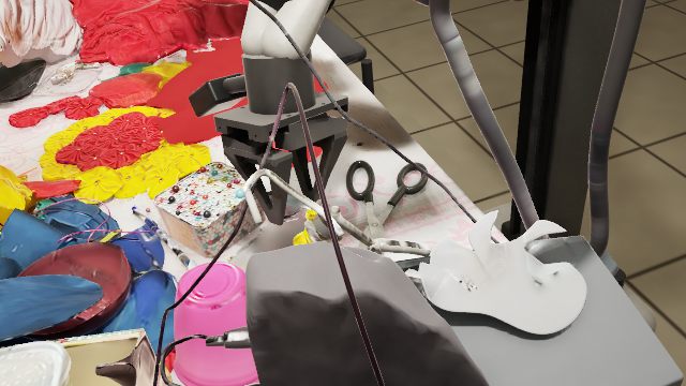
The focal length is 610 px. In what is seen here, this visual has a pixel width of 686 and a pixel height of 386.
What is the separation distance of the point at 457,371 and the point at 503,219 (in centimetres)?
127.8

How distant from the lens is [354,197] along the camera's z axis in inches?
27.07

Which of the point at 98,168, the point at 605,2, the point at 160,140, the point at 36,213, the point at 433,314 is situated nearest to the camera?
the point at 433,314

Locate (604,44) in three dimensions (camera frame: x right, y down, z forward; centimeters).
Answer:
(43.6, -24.8, 102.8)

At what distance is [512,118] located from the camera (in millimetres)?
2249

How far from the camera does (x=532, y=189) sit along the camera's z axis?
4.054ft

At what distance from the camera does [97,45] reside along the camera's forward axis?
107.9 cm

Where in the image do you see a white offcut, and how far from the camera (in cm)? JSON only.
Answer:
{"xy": [549, 292], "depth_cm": 35.1}

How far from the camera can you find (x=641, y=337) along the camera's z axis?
32.5 centimetres

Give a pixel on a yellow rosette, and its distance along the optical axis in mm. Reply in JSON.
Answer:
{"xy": [93, 183], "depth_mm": 739}

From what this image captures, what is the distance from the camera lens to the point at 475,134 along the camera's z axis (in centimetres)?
219.0

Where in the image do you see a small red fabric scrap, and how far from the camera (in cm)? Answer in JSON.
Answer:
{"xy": [40, 190], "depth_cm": 71.9}

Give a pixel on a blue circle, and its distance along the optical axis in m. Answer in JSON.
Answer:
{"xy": [59, 305], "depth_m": 0.510}

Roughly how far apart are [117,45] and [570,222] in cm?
93.2

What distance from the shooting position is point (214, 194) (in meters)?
0.647

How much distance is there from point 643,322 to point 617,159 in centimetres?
182.2

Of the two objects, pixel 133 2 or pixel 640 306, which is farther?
pixel 640 306

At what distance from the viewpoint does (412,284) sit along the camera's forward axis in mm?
296

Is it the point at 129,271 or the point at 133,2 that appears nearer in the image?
the point at 129,271

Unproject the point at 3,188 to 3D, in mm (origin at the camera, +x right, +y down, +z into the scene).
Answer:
(-357, -5, 647)

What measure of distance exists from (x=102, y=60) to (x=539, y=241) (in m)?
0.898
